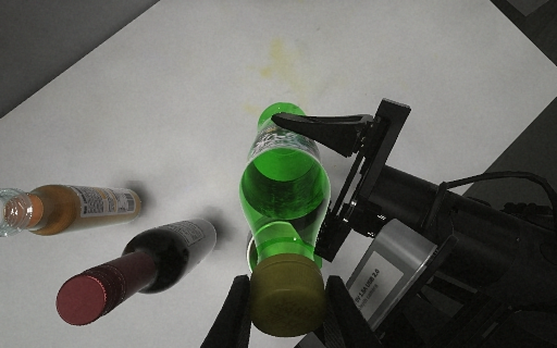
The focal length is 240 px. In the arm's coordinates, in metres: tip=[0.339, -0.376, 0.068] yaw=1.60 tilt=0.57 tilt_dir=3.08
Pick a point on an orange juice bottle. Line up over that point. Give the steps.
Orange juice bottle: at (33, 208)
Where the gripper would land: (283, 274)
Gap right in the image ≈ -0.211 m
Gap up in the image ≈ 0.031 m
Image right, in the arm's axes = (cos(yaw), sin(yaw)) = (cos(1.60), sin(1.60)) = (-0.029, 1.000)
Image up, in the arm's axes = (-sin(yaw), cos(yaw)) = (-1.000, -0.029)
Move = gap right × image right + gap up × image up = -0.211 × (-0.029, 1.000) + 0.031 × (-1.000, -0.029) = (-0.025, -0.212) m
Target = tip + move = (0.339, -0.376) + (-0.025, -0.212) = (0.314, -0.588) m
Length of the move = √((-0.025)² + (-0.212)²) = 0.213 m
Lined up already (within 0.02 m)? 0.213 ≥ 0.02, so no
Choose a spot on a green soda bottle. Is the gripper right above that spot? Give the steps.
Green soda bottle: at (292, 163)
Where the gripper would land: (283, 274)
Gap right in the image ≈ 0.007 m
Gap up in the image ≈ 0.059 m
Image right, in the arm's axes = (cos(yaw), sin(yaw)) = (cos(1.60), sin(1.60)) = (-0.029, 1.000)
Image up, in the arm's axes = (-sin(yaw), cos(yaw)) = (-1.000, -0.029)
Move = gap right × image right + gap up × image up = 0.007 × (-0.029, 1.000) + 0.059 × (-1.000, -0.029) = (-0.059, 0.005) m
Target = tip + move = (0.339, -0.376) + (-0.059, 0.005) = (0.280, -0.371) m
Length of the move = √((-0.059)² + 0.005²) = 0.059 m
Lined up (within 0.02 m)? 0.059 ≥ 0.02, so no
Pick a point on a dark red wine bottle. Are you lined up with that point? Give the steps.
Dark red wine bottle: at (149, 269)
Where the gripper would land: (283, 274)
Gap right in the image ≈ -0.101 m
Gap up in the image ≈ -0.016 m, after correcting for the viewing angle (in raw pixels, the point is above the landing spot)
Image right, in the arm's axes = (cos(yaw), sin(yaw)) = (cos(1.60), sin(1.60)) = (-0.029, 1.000)
Image up, in the arm's axes = (-sin(yaw), cos(yaw)) = (-1.000, -0.029)
Move = gap right × image right + gap up × image up = -0.101 × (-0.029, 1.000) + (-0.016) × (-1.000, -0.029) = (0.019, -0.101) m
Target = tip + move = (0.339, -0.376) + (0.019, -0.101) = (0.358, -0.477) m
Length of the move = √(0.019² + (-0.101)²) = 0.103 m
Lined up (within 0.02 m)? 0.103 ≥ 0.02, so no
